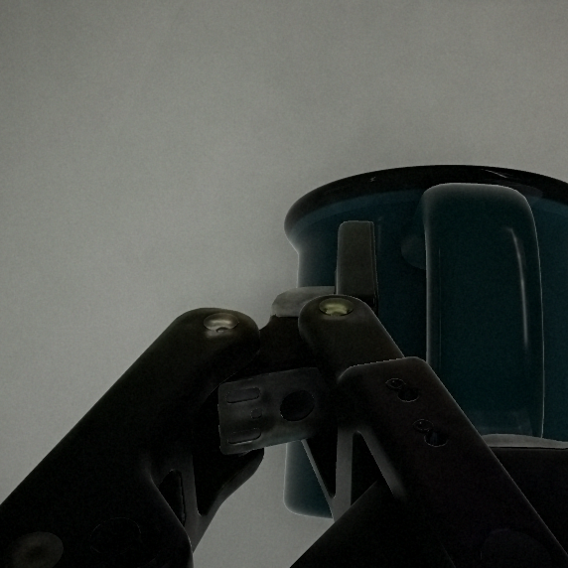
> Measure how far pixel (541, 9) sits above or below the gripper's centerline in the wrist view.
Move 0.8 in up.
> is pixel (403, 168) on the gripper's right side
Write 1 for yes and 0 for no.
0
> How distant is pixel (304, 104) from the gripper fingertips?
approx 7.1 in
> What's the distance from my viewpoint to pixel (541, 9)?
That's 13.4 in.
> How far must the jaws travel forward to reach the level of pixel (403, 168)?
Approximately 1.8 in.
